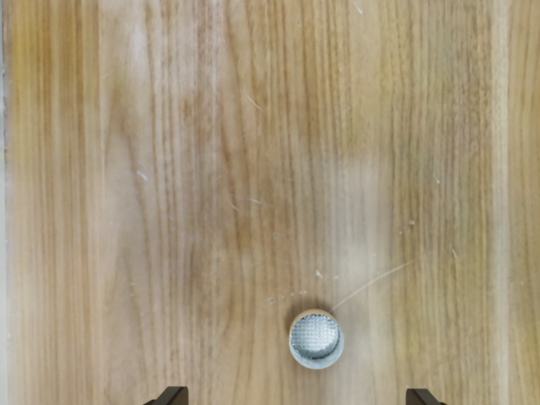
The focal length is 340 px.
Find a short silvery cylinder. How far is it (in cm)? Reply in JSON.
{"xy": [304, 336], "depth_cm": 23.4}
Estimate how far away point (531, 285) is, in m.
0.235
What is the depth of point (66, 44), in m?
0.237
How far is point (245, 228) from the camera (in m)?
0.235
